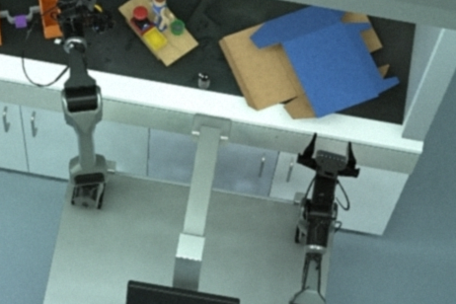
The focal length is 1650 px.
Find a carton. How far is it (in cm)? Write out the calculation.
Location: (272, 58)
Endpoints: (241, 88), (377, 38)
Apparent size = √((377 - 241)² + (88 - 38)²) = 145 px
Actual size ≈ 40.4 cm
Depth = focal length × actual size / apparent size = 1650 × 40.4 / 145 = 459.7 cm
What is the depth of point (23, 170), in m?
5.039
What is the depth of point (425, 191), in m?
5.183
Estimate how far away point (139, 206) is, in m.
4.381
